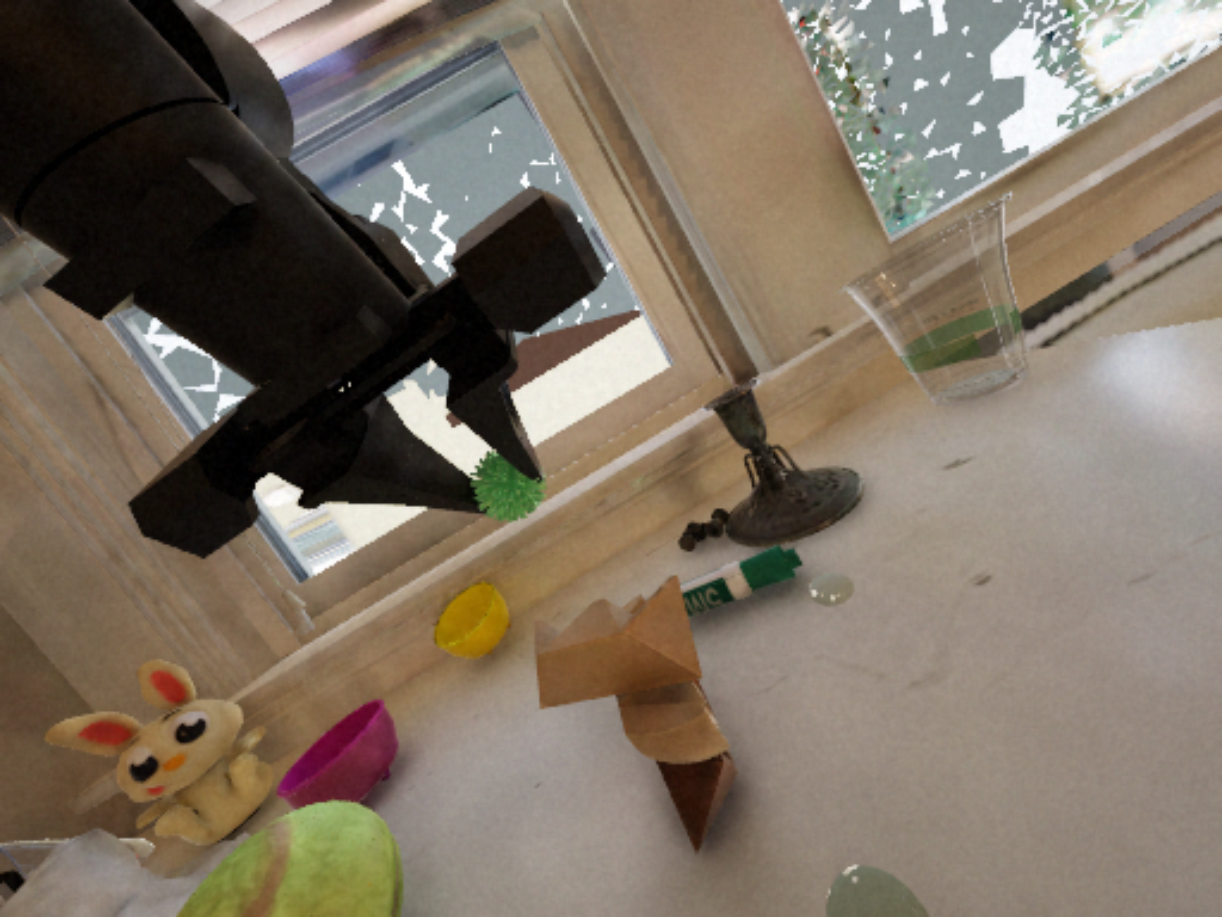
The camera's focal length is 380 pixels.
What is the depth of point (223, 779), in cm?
27.5
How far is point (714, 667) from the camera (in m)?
0.168
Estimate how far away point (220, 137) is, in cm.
9.4
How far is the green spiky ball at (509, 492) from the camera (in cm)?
19.5
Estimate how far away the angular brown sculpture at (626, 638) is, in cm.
12.3
